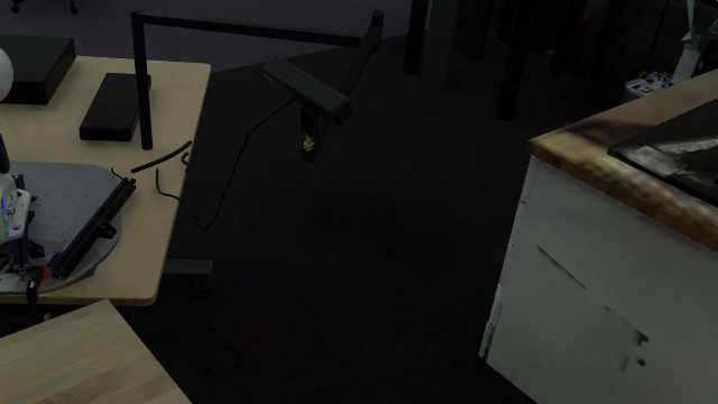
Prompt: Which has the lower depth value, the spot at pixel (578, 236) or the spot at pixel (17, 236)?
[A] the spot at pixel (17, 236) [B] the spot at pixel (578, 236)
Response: [A] the spot at pixel (17, 236)

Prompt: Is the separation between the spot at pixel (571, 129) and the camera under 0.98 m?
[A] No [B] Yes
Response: [A] No

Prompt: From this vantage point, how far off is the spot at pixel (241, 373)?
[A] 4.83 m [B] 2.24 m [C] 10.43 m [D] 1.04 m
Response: [B] 2.24 m

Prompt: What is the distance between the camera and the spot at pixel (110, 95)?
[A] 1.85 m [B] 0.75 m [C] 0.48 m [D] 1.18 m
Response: [A] 1.85 m

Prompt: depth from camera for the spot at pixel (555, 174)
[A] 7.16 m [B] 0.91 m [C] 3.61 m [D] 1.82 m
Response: [D] 1.82 m

